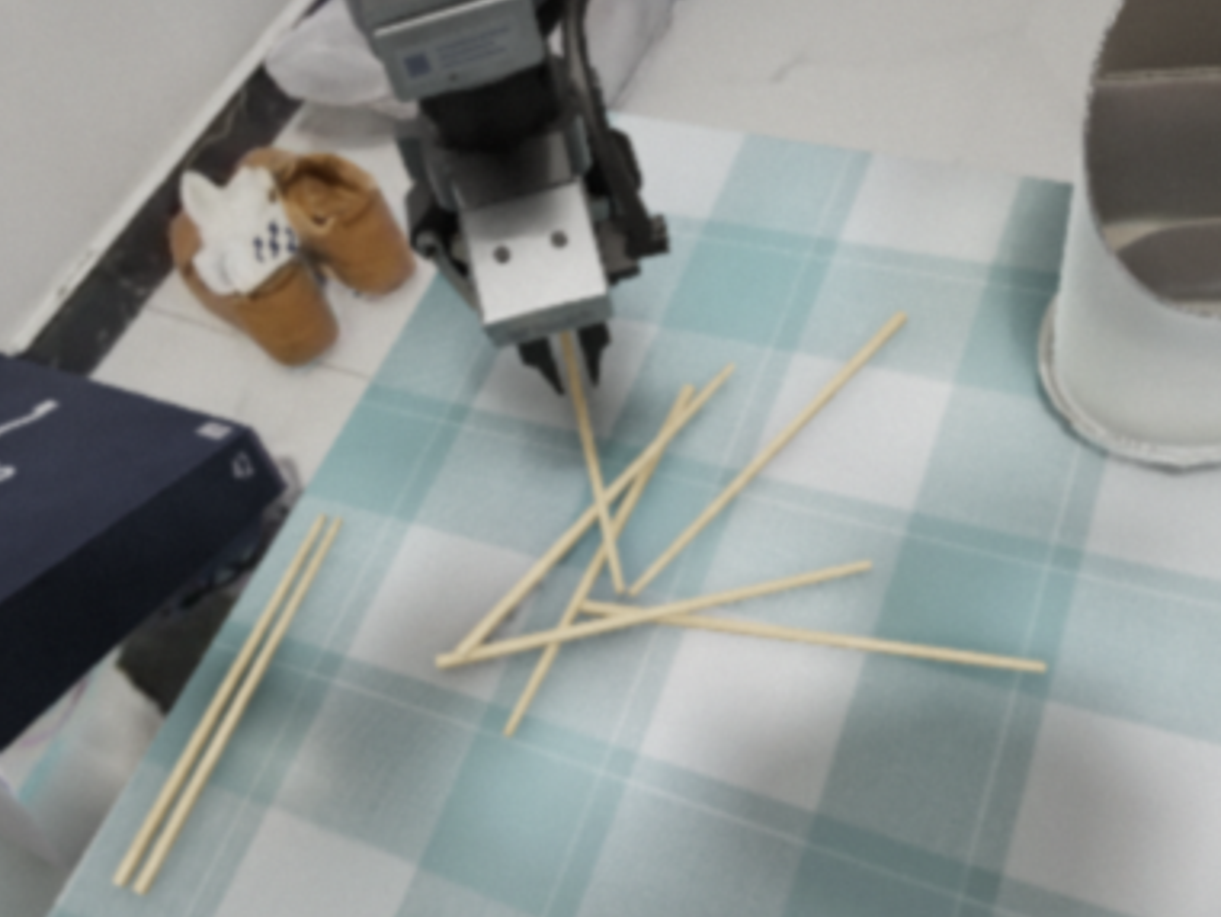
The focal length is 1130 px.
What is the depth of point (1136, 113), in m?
0.420
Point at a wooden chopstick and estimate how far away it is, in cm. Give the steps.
Location: (674, 620)
Opposite edges: (666, 618), (1044, 667)
Size in the image = √((1044 − 666)² + (667 − 618)²) = 381 px
Real size ≈ 15.8 cm
Depth = focal length × real size / size in the image = 1130 × 15.8 / 381 = 46.9 cm
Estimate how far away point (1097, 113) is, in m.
0.423
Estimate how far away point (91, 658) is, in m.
0.875
